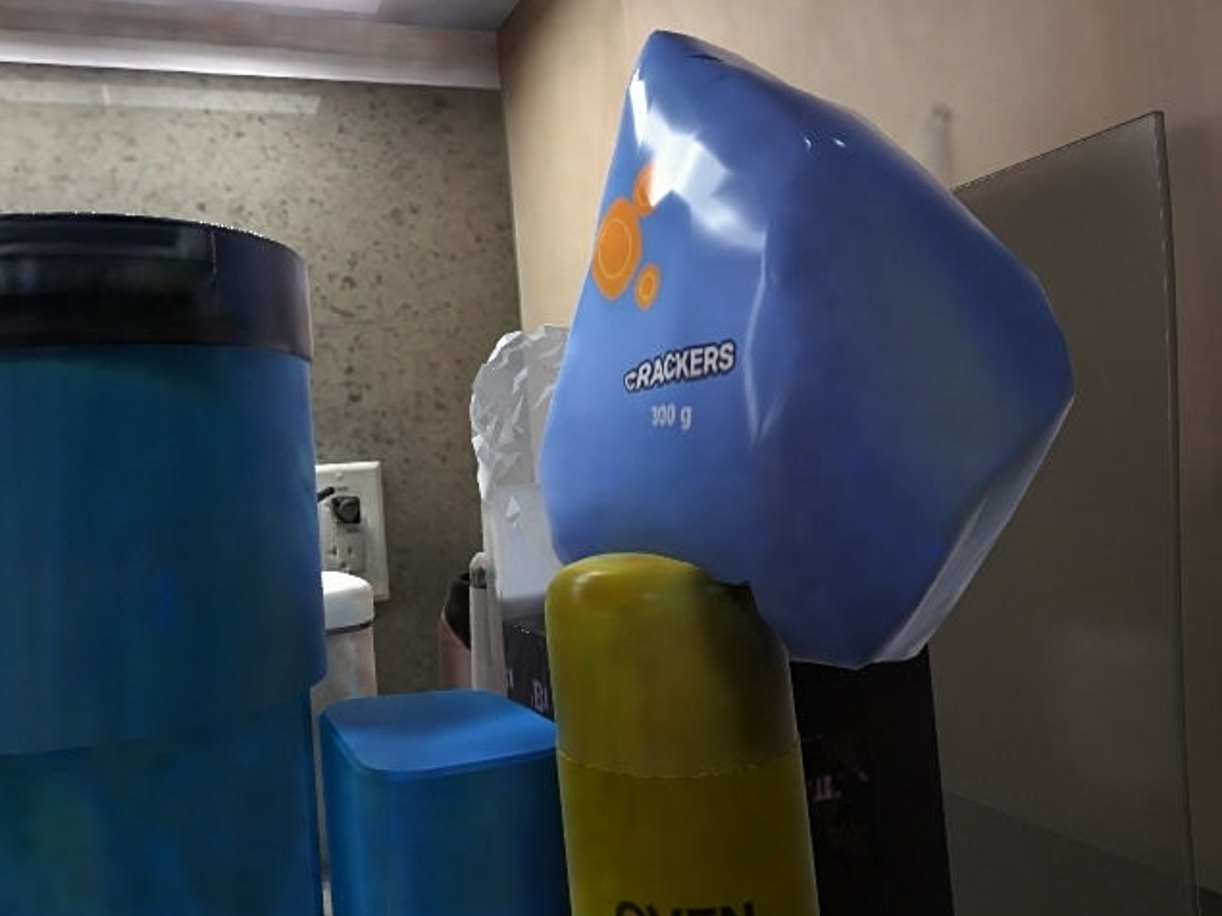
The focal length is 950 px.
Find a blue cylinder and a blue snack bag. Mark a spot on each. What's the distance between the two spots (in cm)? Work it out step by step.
Blue cylinder: at (52, 462), depth ≈ 19.7 cm
Blue snack bag: at (738, 339), depth ≈ 23.4 cm
Difference across the image ≈ 15.6 cm
Depth difference = 23.4 - 19.7 = 3.7 cm
Total distance = √(difference across the image² + depth difference²) = √(15.6² + 3.7²) = 16.0 cm
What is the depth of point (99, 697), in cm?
19.7
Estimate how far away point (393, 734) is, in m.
0.317
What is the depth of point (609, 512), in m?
0.279
